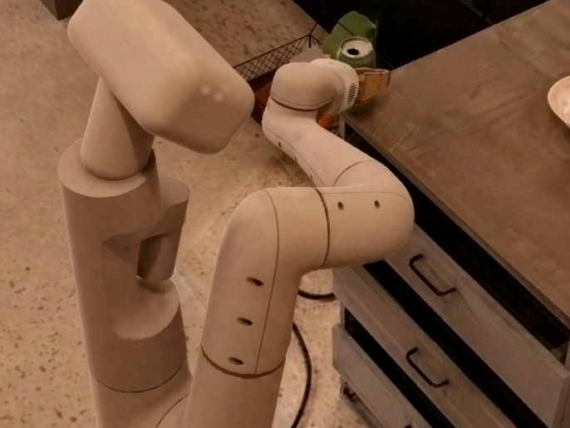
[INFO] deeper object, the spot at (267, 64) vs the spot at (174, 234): the spot at (267, 64)
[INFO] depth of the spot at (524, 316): 2.05 m
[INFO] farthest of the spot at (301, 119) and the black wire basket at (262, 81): the black wire basket at (262, 81)
